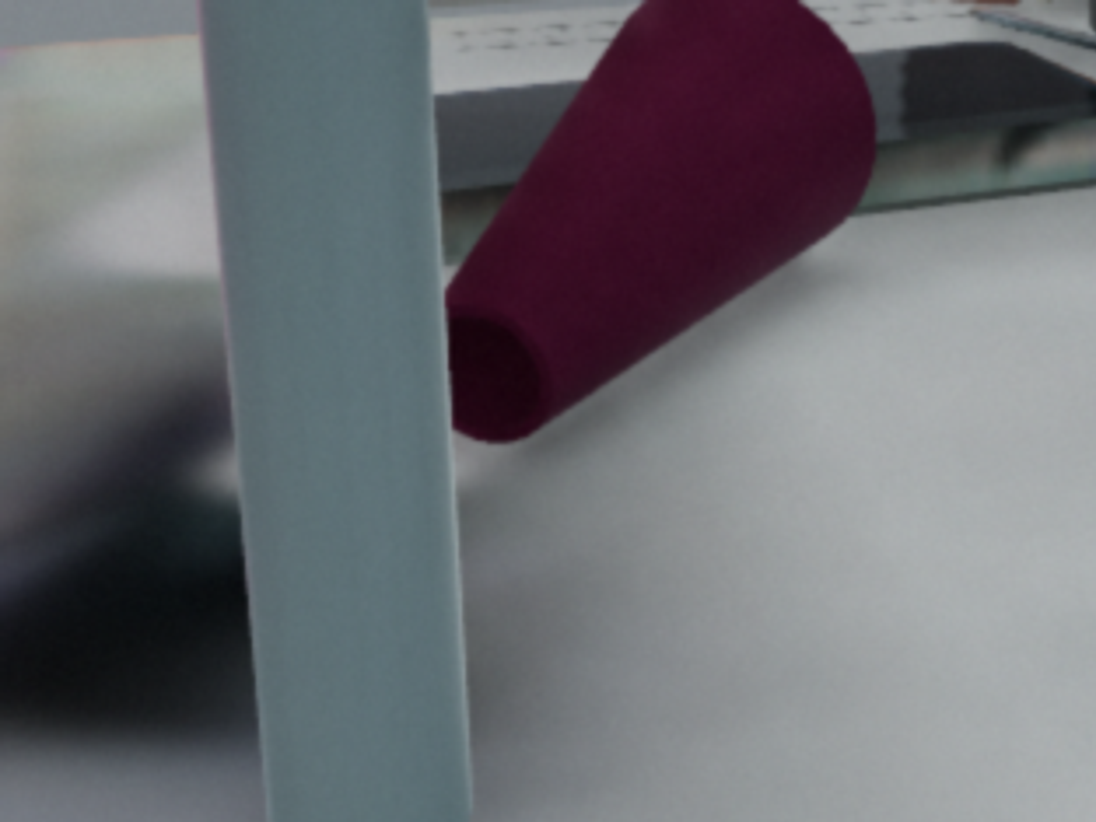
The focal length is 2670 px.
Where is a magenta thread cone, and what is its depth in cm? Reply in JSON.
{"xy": [656, 215], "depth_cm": 39.3}
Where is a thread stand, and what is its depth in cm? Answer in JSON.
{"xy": [295, 120], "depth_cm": 23.5}
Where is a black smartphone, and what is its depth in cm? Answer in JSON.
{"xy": [1038, 120], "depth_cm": 49.7}
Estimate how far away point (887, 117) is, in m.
0.50
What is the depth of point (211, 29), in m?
0.24
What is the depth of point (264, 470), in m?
0.25
